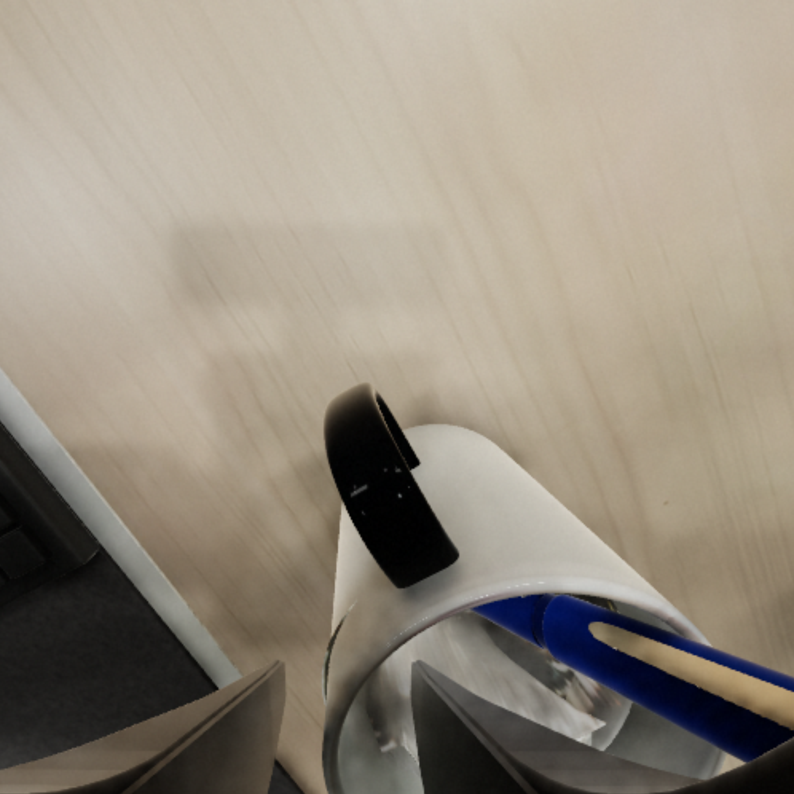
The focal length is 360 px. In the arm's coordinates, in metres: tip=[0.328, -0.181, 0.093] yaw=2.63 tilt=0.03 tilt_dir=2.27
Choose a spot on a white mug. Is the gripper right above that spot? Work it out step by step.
White mug: pixel (445, 504)
Where the gripper would land: (348, 627)
Gap right in the picture ≈ 0.024 m
Gap up in the picture ≈ 0.045 m
Picture right, in the arm's axes = (cos(yaw), sin(yaw)) = (cos(2.63), sin(2.63)) = (-0.872, 0.490)
Picture up, in the arm's axes = (-sin(yaw), cos(yaw)) = (-0.490, -0.872)
Move = gap right · picture right + gap up · picture up = 0.024 · (-0.872, 0.490) + 0.045 · (-0.490, -0.872) = (-0.043, -0.027) m
New position = tip + move = (0.328, -0.181) + (-0.043, -0.027) = (0.285, -0.208) m
Length of the move = √((-0.043)² + (-0.027)²) = 0.051 m
Lined up (within 0.02 m)? 0.051 ≥ 0.02, so no
